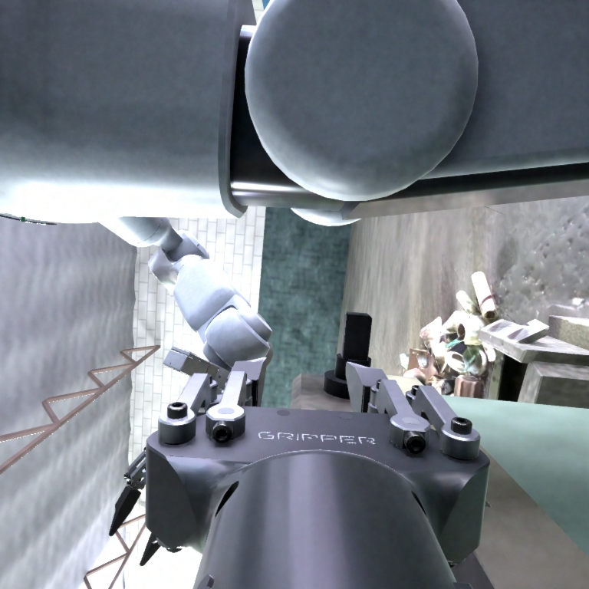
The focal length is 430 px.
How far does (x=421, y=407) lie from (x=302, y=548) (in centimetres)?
9.5

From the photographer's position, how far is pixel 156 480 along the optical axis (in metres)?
0.11

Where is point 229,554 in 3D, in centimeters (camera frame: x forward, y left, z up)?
(6.8, 1.0, -4.1)

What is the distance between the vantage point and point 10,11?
0.28m

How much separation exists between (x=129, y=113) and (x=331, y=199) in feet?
0.53

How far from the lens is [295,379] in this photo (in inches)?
13.01

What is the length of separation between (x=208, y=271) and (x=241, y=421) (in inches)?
25.20

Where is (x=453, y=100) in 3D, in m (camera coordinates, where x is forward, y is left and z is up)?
(0.248, -0.092, 0.112)

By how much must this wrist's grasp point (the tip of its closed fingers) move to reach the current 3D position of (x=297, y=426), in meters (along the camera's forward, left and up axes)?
(-0.105, 0.005, -0.002)

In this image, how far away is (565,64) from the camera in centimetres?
27.6

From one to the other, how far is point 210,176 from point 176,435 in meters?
0.24

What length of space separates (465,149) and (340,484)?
26.3 centimetres

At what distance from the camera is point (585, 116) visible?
0.28m

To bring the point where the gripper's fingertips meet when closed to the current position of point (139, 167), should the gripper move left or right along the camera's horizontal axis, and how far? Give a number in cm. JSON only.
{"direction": "left", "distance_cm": 11.8}

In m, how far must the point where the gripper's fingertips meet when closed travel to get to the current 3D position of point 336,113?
0.14

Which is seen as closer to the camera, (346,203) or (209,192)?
(209,192)

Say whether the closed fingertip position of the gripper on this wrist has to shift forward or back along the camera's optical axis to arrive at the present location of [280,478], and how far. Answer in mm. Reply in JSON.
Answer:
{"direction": "back", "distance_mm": 151}

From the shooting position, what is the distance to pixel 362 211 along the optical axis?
1.249 ft

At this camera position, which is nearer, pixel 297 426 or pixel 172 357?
pixel 297 426

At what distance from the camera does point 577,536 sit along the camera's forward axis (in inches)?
12.75

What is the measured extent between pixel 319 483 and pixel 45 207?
1.140ft

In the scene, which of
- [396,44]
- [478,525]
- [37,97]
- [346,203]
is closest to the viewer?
[478,525]

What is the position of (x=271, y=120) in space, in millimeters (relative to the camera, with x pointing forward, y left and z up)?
(254, 14, 103)

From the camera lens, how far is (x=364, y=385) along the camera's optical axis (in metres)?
0.17

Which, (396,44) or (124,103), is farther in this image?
(124,103)

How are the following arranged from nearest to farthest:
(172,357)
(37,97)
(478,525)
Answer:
(478,525)
(37,97)
(172,357)

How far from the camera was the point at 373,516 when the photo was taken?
70 mm
